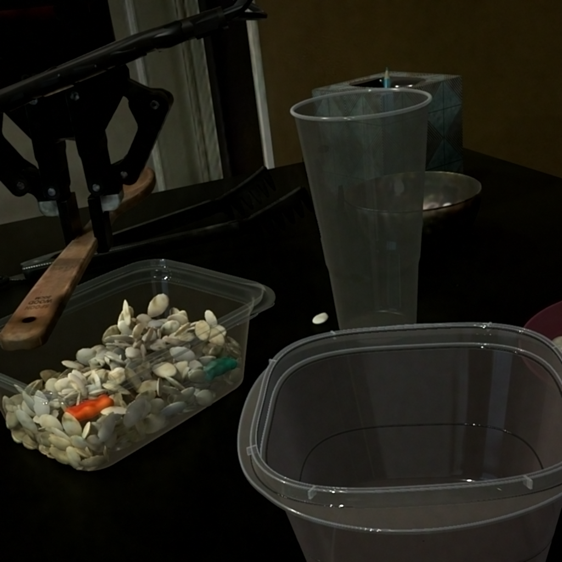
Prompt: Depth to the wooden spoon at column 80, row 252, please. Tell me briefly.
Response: Approximately 54.1cm.

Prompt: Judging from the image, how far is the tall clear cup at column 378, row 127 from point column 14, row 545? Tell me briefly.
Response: Best guess: 33.1cm.

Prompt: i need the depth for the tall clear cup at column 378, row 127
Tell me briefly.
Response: About 57.8cm.

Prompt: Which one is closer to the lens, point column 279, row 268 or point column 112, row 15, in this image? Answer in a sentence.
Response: I'd say point column 279, row 268.

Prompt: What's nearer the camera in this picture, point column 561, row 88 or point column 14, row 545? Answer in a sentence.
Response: Point column 14, row 545 is closer to the camera.

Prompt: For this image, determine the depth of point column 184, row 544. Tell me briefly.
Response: 46.6cm or so.

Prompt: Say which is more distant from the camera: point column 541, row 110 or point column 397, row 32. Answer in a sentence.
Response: Point column 397, row 32 sits farther back.

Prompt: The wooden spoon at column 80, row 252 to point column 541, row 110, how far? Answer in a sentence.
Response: It comes to 64.2cm.

